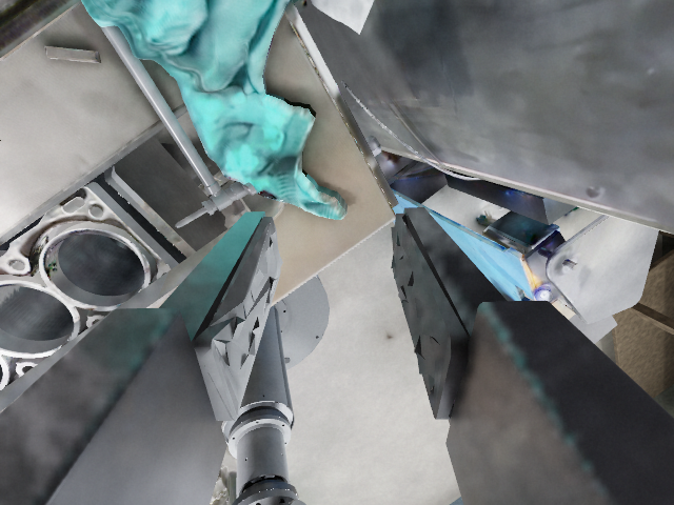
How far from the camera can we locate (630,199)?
0.934ft

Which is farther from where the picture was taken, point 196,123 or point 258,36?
point 196,123

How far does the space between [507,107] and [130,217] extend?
0.422 metres

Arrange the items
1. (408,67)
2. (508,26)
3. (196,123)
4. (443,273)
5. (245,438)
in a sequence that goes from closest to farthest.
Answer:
(443,273)
(196,123)
(508,26)
(408,67)
(245,438)

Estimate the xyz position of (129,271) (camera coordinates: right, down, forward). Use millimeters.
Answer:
(-267, 25, 400)

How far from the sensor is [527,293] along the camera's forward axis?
63.6 cm

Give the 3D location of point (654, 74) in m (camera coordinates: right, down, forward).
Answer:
(0.216, -0.122, 0.212)

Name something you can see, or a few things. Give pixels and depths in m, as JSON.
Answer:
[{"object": "turquoise rag", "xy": [221, 51], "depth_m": 0.196}]

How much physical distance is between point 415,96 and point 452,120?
8.7 centimetres

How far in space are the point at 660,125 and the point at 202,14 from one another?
32.4 cm

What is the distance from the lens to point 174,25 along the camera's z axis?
6.99 inches

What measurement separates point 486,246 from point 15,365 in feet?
2.456

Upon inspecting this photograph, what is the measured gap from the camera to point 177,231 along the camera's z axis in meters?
0.356

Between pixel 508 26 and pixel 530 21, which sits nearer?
pixel 530 21

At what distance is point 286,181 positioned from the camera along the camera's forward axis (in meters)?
0.263

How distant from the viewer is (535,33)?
0.266 meters

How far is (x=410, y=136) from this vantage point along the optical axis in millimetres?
614

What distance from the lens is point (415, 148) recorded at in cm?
62.9
